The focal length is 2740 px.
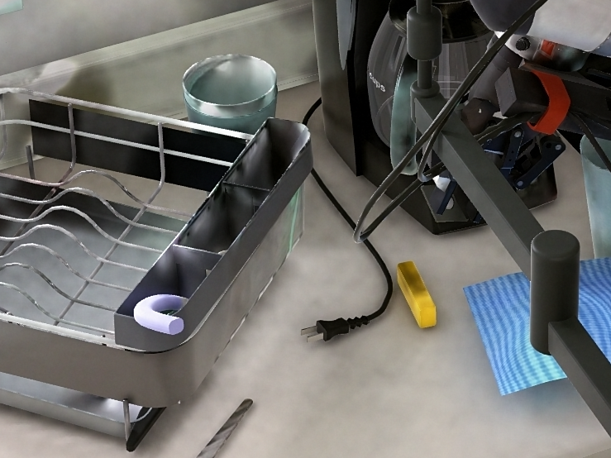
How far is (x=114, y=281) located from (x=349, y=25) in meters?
0.326

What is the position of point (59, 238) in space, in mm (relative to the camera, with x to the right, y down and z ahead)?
(-233, 9, 2587)

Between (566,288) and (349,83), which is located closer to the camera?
(566,288)

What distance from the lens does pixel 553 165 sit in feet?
8.779

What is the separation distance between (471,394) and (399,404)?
0.211ft

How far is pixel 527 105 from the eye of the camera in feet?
7.516

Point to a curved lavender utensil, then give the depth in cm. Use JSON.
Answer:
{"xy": [149, 306], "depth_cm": 225.2}

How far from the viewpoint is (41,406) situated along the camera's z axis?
93.90 inches

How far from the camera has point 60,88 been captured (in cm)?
269.4

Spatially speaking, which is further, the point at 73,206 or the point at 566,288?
the point at 73,206

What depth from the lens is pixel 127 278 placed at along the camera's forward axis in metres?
2.539

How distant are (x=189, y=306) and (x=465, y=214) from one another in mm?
405

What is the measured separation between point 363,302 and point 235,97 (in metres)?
0.249

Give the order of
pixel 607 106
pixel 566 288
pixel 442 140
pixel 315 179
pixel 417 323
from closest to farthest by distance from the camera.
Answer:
pixel 566 288
pixel 442 140
pixel 607 106
pixel 417 323
pixel 315 179

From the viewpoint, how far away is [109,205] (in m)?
2.532

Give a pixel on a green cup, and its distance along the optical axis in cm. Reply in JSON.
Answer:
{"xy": [223, 81], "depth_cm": 260.6}

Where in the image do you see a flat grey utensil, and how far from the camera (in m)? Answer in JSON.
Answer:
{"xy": [217, 441], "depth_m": 2.362}

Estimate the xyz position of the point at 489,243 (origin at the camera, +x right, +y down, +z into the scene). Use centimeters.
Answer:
(17.3, 1.4, 257.9)

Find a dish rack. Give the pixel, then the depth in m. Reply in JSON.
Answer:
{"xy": [157, 148], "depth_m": 2.572}

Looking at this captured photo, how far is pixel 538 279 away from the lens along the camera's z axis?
2010mm

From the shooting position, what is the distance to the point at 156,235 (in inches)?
102.00
